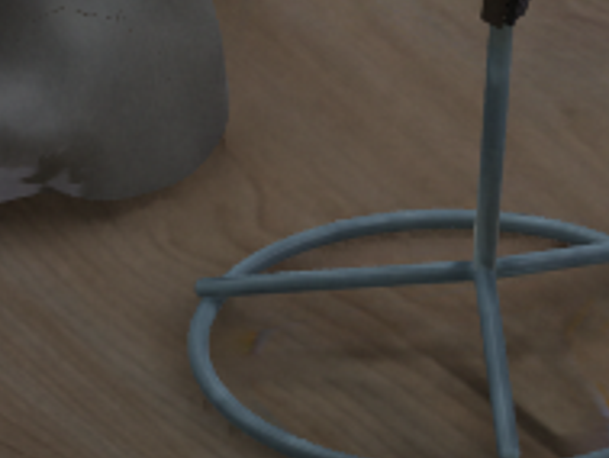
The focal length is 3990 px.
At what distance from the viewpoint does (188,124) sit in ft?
3.665

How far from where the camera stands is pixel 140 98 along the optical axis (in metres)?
1.102

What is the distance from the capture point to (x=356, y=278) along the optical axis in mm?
1031

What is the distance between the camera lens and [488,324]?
1003 mm

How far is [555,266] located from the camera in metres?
1.035

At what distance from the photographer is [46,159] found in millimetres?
1084

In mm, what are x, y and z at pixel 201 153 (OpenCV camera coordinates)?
(-29, -21, 1124)

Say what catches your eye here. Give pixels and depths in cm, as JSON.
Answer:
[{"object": "white wire hook stand", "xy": [491, 149], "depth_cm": 100.0}]

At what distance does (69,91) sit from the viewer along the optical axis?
3.562ft

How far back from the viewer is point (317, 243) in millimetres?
1080
